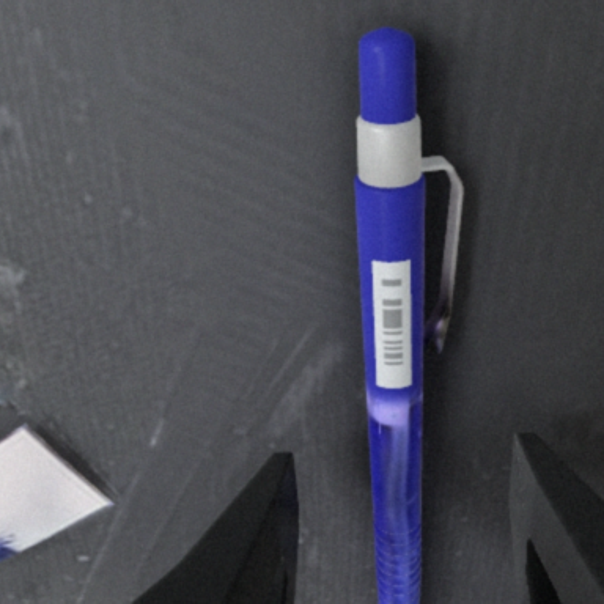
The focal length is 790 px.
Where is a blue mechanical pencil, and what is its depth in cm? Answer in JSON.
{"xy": [398, 497], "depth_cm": 12.1}
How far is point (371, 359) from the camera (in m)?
0.109
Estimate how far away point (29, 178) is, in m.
0.102
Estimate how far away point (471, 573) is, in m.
0.143
